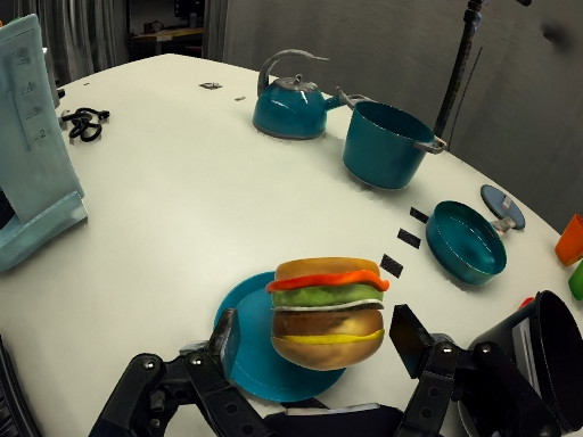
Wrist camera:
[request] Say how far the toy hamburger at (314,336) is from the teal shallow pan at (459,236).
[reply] about 25.4 cm
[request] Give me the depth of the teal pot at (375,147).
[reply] about 27.2 cm
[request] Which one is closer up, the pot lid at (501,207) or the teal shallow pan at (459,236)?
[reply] the teal shallow pan
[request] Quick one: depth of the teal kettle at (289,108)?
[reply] about 33.7 cm
